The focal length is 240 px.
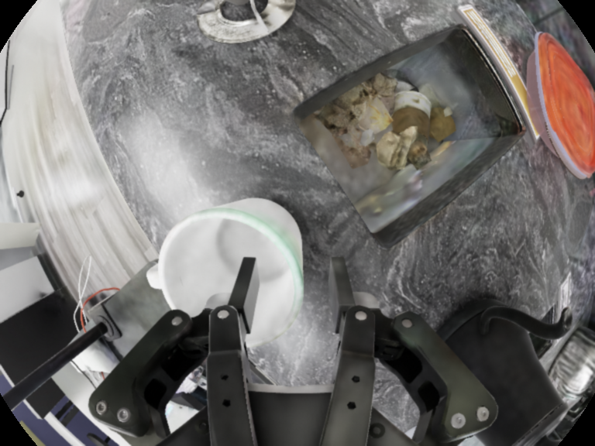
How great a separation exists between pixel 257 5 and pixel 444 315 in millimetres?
375

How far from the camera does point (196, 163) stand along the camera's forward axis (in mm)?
191

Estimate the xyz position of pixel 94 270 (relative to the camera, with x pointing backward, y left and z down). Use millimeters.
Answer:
(-1183, 1405, 329)

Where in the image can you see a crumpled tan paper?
[392, 143]

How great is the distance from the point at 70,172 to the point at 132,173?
1.672 meters

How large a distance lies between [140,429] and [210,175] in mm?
186

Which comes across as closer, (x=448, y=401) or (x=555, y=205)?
(x=448, y=401)

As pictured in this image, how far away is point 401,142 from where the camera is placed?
360 mm

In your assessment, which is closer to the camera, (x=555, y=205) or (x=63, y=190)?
(x=555, y=205)

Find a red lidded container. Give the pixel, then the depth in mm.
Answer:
(537, 119), 149 mm

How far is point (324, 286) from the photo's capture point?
207 mm

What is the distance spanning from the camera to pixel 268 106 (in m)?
0.180

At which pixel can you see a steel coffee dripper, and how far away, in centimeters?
[208, 24], 16.2 centimeters

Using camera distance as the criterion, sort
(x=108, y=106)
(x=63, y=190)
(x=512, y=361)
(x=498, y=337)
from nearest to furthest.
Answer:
(x=512, y=361) < (x=498, y=337) < (x=108, y=106) < (x=63, y=190)

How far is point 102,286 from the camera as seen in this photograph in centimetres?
120.1

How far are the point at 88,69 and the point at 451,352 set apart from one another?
16.43 inches

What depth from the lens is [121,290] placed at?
1.185 feet

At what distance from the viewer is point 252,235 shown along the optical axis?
0.630ft

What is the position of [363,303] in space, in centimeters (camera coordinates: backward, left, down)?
(-9.7, -2.9, 3.5)

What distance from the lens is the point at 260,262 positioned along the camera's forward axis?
7.72 inches
